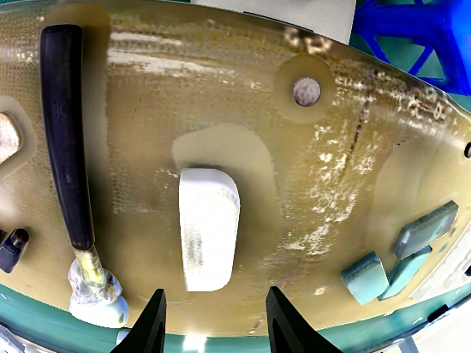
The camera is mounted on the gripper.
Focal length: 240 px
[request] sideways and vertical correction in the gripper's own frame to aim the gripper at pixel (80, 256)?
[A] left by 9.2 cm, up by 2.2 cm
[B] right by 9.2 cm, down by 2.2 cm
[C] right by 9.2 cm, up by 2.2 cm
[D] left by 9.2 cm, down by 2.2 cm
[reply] [D]
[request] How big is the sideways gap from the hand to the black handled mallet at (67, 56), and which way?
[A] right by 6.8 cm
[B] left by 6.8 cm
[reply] [B]
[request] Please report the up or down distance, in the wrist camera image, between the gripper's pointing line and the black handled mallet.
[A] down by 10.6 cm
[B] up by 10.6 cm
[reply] [B]
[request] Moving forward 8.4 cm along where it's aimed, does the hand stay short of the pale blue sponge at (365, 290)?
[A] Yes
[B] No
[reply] [B]
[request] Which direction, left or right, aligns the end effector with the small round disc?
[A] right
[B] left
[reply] [A]
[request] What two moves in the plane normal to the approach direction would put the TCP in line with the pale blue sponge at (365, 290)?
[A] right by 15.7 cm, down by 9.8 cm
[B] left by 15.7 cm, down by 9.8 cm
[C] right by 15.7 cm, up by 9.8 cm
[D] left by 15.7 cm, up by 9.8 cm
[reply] [A]
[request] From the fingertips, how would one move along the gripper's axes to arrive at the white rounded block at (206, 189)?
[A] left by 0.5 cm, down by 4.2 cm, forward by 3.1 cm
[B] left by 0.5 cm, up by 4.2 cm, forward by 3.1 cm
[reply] [B]
